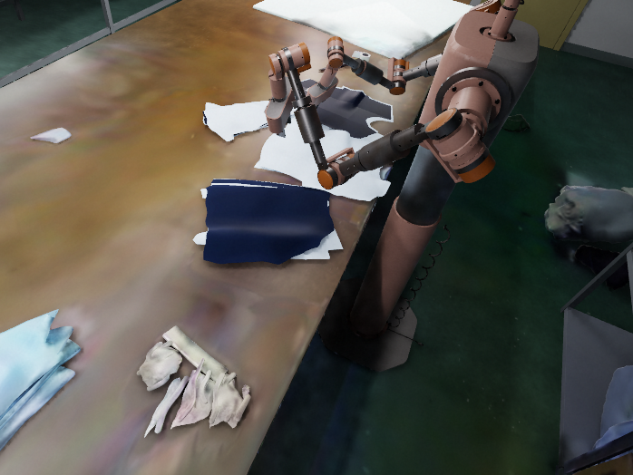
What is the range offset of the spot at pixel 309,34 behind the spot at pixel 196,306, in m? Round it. 1.3
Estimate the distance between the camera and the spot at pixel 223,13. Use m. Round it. 2.4
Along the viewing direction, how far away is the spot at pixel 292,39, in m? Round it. 2.3
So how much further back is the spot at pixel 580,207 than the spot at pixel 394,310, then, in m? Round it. 0.4
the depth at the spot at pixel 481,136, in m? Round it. 0.9
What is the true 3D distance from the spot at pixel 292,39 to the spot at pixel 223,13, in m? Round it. 0.5
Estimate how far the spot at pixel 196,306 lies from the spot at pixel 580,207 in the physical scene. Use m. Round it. 2.4
